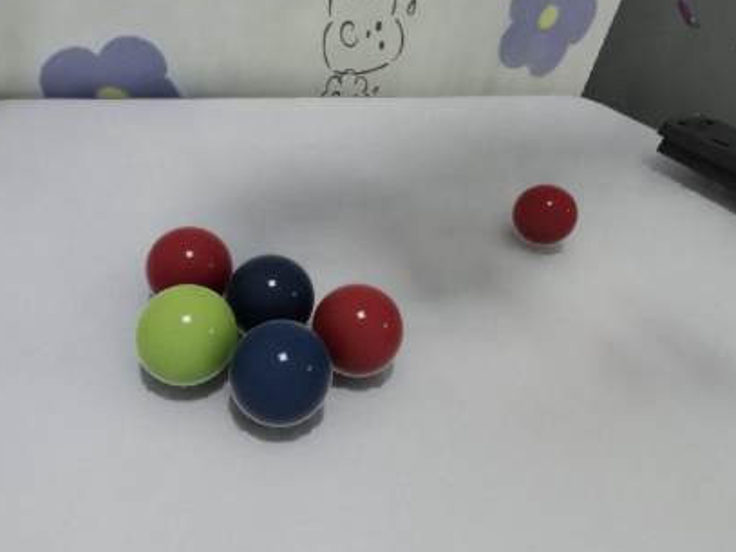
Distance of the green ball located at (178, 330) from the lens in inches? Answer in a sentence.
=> I'd estimate 6.6 inches.
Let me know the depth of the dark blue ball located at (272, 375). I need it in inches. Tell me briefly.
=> Depth: 6.4 inches.
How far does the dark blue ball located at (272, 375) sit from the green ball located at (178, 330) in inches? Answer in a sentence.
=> I'd say 1.4 inches.
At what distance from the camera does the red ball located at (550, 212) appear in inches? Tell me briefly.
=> Close to 11.5 inches.
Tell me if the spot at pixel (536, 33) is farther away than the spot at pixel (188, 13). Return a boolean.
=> true
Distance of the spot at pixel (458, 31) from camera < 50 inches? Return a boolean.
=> true
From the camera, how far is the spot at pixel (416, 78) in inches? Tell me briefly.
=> Depth: 20.6 inches.
